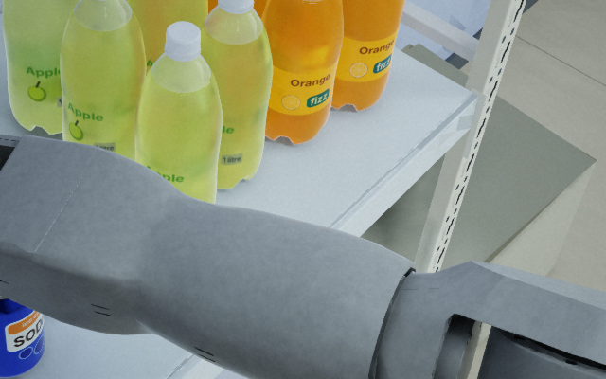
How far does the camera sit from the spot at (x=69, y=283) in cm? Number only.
76.9
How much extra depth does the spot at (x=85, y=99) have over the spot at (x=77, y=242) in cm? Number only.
40.3
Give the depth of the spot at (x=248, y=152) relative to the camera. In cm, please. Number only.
122.4
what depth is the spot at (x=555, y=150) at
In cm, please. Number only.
231.5
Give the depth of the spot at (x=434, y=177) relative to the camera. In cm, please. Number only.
223.0
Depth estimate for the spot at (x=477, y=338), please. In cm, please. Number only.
76.9
